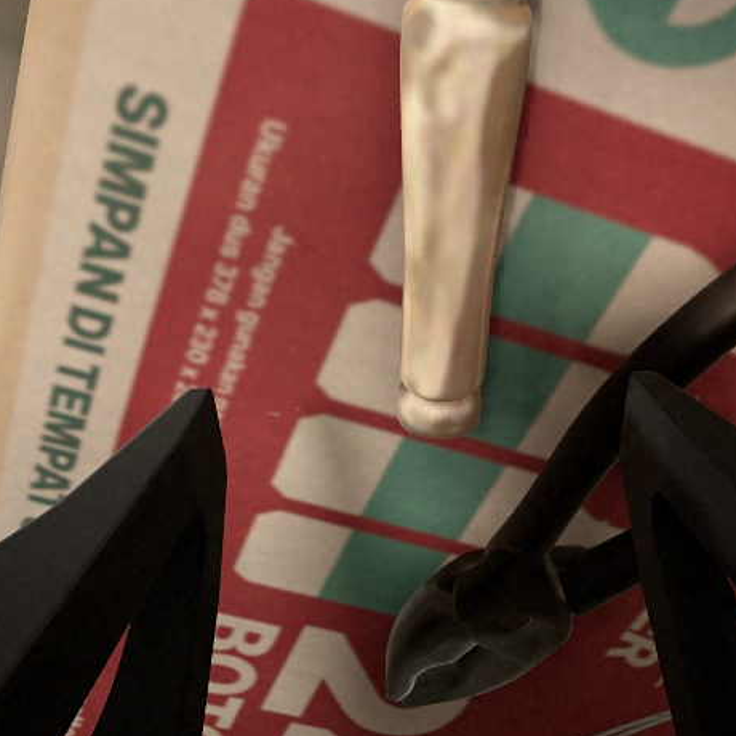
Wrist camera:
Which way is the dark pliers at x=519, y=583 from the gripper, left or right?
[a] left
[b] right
b
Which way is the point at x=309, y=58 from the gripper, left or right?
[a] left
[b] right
a
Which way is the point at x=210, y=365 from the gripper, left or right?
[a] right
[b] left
b
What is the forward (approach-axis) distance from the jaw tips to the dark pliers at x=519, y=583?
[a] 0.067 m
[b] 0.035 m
b
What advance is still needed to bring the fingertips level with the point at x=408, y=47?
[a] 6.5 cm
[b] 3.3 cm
b
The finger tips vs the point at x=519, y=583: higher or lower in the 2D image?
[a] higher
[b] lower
a
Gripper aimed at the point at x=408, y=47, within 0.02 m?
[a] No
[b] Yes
a
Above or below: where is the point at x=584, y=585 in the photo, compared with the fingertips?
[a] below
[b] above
a
